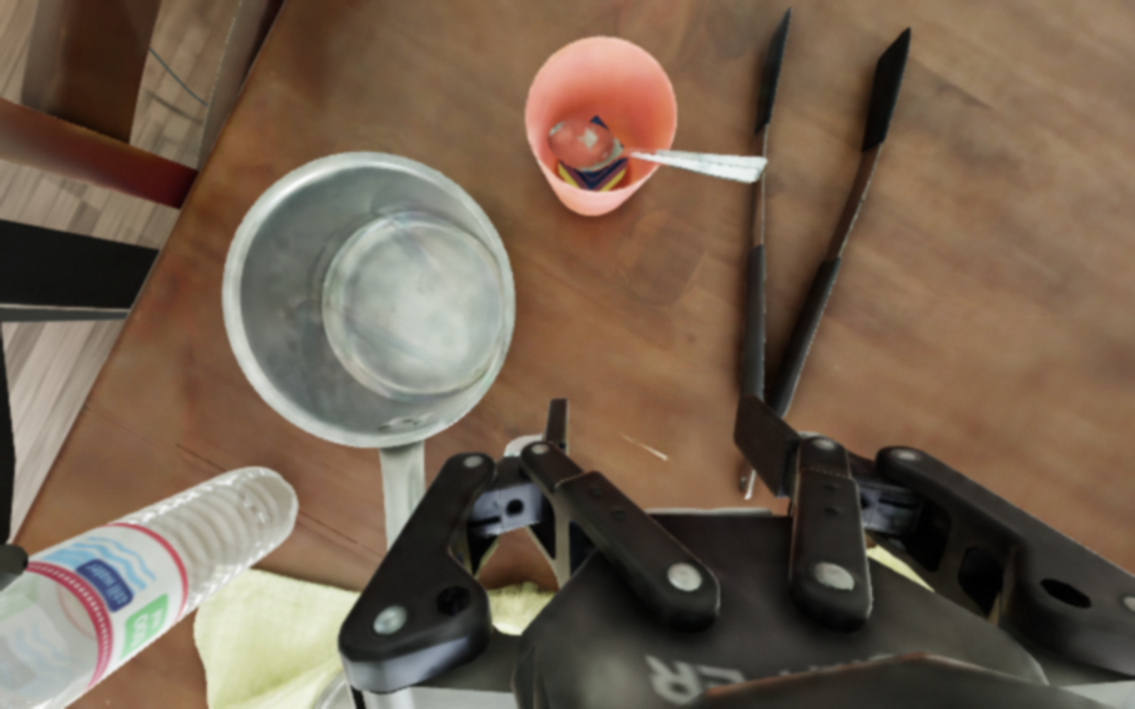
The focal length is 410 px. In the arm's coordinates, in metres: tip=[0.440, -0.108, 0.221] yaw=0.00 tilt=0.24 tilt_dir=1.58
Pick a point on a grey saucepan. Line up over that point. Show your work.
Grey saucepan: at (356, 251)
Going straight down, the gripper lands at: (613, 373)
Gap right in the picture ~ -0.180 m
Gap up in the picture ~ 0.089 m
Picture right, in the arm's axes = (cos(yaw), sin(yaw)) = (cos(0.00), sin(0.00)) = (1.000, 0.000)
Picture up, in the arm's axes = (-sin(yaw), cos(yaw)) = (0.000, 1.000)
Move = gap right * picture right + gap up * picture up = -0.180 * (1.000, 0.000) + 0.089 * (0.000, 1.000) = (-0.180, 0.089) m
Target = tip + move = (0.440, -0.108) + (-0.180, 0.089) = (0.260, -0.019) m
Distance to move = sqrt((-0.180)**2 + 0.089**2) = 0.201 m
Lined up before the move (within 0.02 m)? 0.201 >= 0.02, so no
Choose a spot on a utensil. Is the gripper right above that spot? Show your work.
Utensil: at (578, 154)
Going straight down, the gripper lands at: (613, 373)
Gap right in the picture ~ -0.025 m
Gap up in the picture ~ 0.137 m
Picture right, in the arm's axes = (cos(yaw), sin(yaw)) = (cos(0.00), sin(0.00)) = (1.000, 0.000)
Picture up, in the arm's axes = (-sin(yaw), cos(yaw)) = (0.000, 1.000)
Move = gap right * picture right + gap up * picture up = -0.025 * (1.000, 0.000) + 0.137 * (0.000, 1.000) = (-0.025, 0.137) m
Target = tip + move = (0.440, -0.108) + (-0.025, 0.137) = (0.415, 0.029) m
Distance to move = sqrt((-0.025)**2 + 0.137**2) = 0.139 m
Lined up (within 0.02 m)? 0.139 >= 0.02, so no
